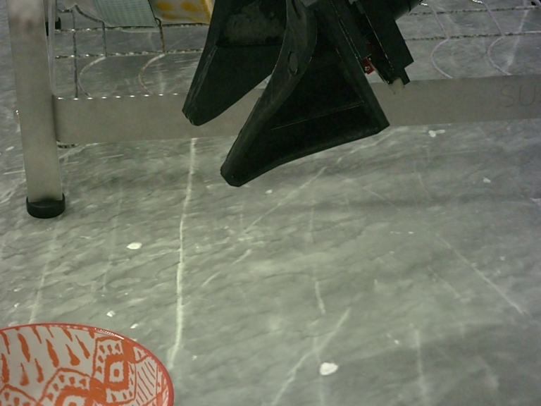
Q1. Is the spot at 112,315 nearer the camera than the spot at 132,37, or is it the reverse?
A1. the spot at 112,315

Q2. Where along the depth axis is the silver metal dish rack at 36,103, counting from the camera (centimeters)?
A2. around 89.4 cm

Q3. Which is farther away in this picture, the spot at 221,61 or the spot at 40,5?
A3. the spot at 40,5

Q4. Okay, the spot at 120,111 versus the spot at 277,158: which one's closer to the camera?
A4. the spot at 277,158

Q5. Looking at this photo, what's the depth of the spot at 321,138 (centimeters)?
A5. around 72.6 cm

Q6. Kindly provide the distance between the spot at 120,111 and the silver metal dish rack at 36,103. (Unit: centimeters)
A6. around 4.9 cm

